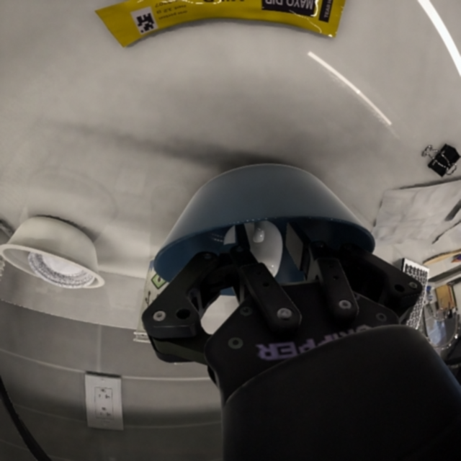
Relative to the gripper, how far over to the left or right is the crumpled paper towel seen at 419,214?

right 21.7 centimetres

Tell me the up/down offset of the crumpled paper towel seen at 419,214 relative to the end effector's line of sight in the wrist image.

up 0.5 centimetres

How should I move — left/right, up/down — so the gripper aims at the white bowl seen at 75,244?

left 19.8 centimetres, down 2.5 centimetres

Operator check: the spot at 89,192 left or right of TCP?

left

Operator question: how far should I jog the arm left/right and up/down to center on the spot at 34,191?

left 22.6 centimetres, up 4.4 centimetres

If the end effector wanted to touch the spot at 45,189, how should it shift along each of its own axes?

left 20.7 centimetres, up 4.4 centimetres, forward 1.9 centimetres

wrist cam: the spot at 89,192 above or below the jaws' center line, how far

up 3.4 centimetres

